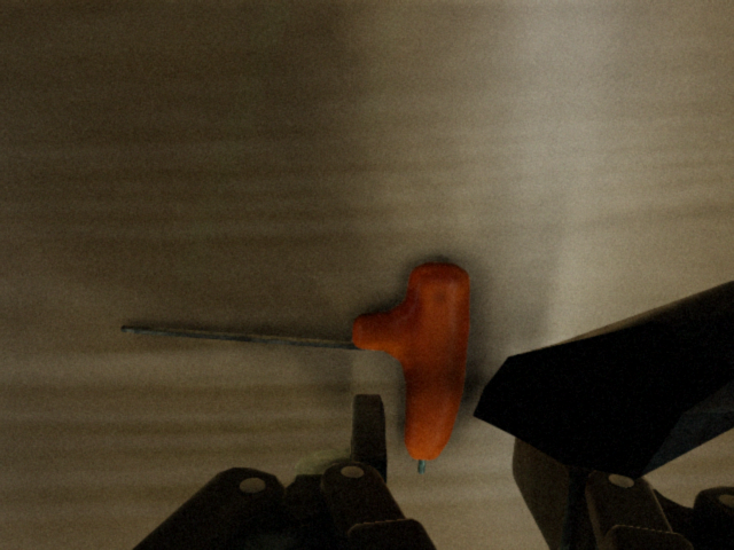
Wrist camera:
To line up on point (427, 501), the camera view shows the gripper should go down.
To line up on point (399, 331), the camera view shows the gripper should go up.
For a straight-on approach to point (207, 378), shift the end effector 6.7 cm to the left and 0.8 cm up.
The side offset from the fingertips to point (399, 331) works out to 1.2 cm to the left.
